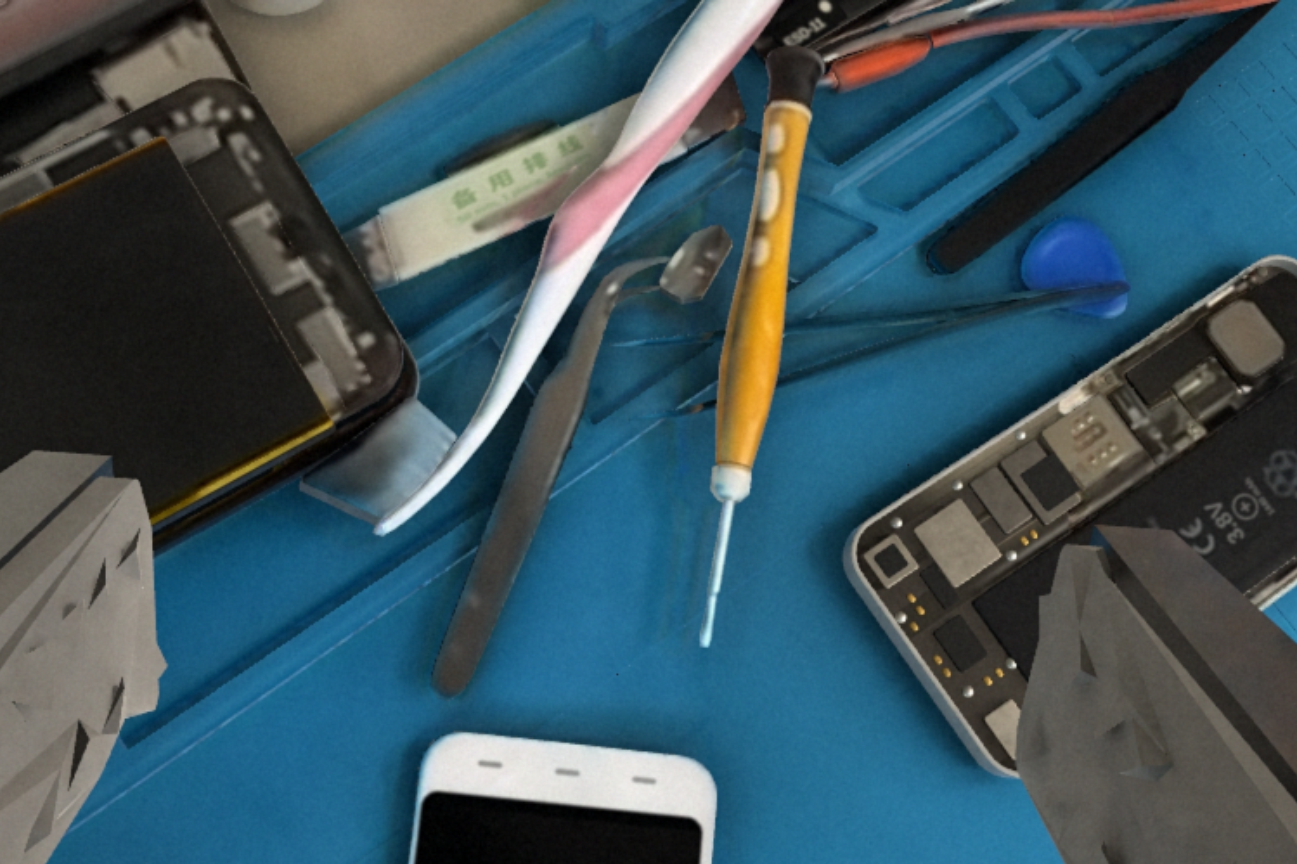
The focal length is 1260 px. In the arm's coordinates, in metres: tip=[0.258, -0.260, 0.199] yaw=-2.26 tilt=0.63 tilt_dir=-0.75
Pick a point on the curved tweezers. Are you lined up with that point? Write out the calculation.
Curved tweezers: pixel (461, 655)
Going straight down, the gripper lands at: (548, 734)
Gap right in the image ≈ -0.018 m
Gap up in the image ≈ 0.014 m
Image right, in the arm's axes = (cos(yaw), sin(yaw)) = (cos(-2.26), sin(-2.26)) = (-0.636, -0.772)
Image up, in the arm's axes = (-sin(yaw), cos(yaw)) = (0.772, -0.636)
Move = gap right × image right + gap up × image up = -0.018 × (-0.636, -0.772) + 0.014 × (0.772, -0.636) = (0.022, 0.005) m
Target = tip + move = (0.258, -0.260) + (0.022, 0.005) = (0.280, -0.255) m
Length of the move = √(0.022² + 0.005²) = 0.023 m
Lined up (within 0.02 m)? 0.023 ≥ 0.02, so no
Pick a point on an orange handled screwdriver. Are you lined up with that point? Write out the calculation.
Orange handled screwdriver: pixel (776, 175)
Going straight down, the gripper lands at: (548, 734)
Gap right in the image ≈ 0.038 m
Gap up in the image ≈ 0.116 m
Image right, in the arm's axes = (cos(yaw), sin(yaw)) = (cos(-2.26), sin(-2.26)) = (-0.636, -0.772)
Image up, in the arm's axes = (-sin(yaw), cos(yaw)) = (0.772, -0.636)
Move = gap right × image right + gap up × image up = 0.038 × (-0.636, -0.772) + 0.116 × (0.772, -0.636) = (0.065, -0.103) m
Target = tip + move = (0.258, -0.260) + (0.065, -0.103) = (0.323, -0.363) m
Length of the move = √(0.065² + (-0.103)²) = 0.122 m
Lined up (within 0.02 m)? 0.122 ≥ 0.02, so no
